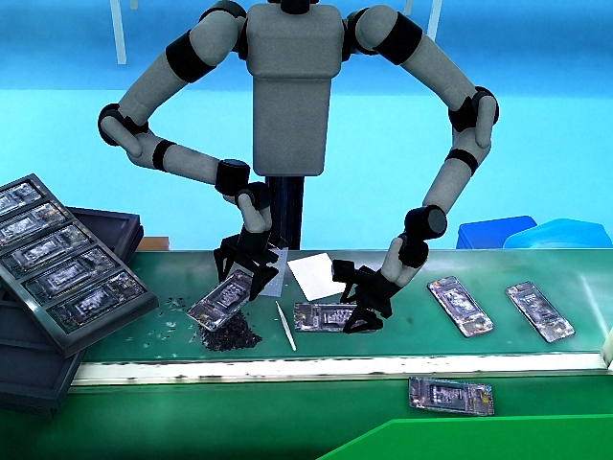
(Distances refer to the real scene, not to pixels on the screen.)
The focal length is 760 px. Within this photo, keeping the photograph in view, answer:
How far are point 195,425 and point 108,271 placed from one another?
0.367m

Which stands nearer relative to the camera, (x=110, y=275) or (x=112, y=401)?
(x=112, y=401)

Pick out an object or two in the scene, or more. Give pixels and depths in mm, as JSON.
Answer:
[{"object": "tray", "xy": [8, 278], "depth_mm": 1520}, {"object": "white sheet", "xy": [310, 275], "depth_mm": 1701}, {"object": "phone", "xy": [322, 317], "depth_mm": 1525}]

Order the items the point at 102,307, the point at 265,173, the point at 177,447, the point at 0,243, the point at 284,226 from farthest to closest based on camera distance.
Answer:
1. the point at 284,226
2. the point at 265,173
3. the point at 0,243
4. the point at 102,307
5. the point at 177,447

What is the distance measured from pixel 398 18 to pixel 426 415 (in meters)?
0.765

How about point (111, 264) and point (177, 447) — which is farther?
point (111, 264)

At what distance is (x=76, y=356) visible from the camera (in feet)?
4.668

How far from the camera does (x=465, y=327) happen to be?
1.605 metres

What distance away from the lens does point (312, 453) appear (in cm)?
138.7

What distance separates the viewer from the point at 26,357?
1423 millimetres

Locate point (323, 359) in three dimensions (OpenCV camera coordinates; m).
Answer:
(0.034, 0.261, 1.528)

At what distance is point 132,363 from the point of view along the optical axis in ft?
4.905

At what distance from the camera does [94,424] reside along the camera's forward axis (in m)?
1.408

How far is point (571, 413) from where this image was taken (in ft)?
4.866

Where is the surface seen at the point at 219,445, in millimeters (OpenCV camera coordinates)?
(-159, 393, 1390)

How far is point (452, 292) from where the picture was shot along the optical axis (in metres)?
1.677

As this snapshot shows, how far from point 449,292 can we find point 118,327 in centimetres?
71.3

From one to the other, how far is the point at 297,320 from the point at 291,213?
573 mm
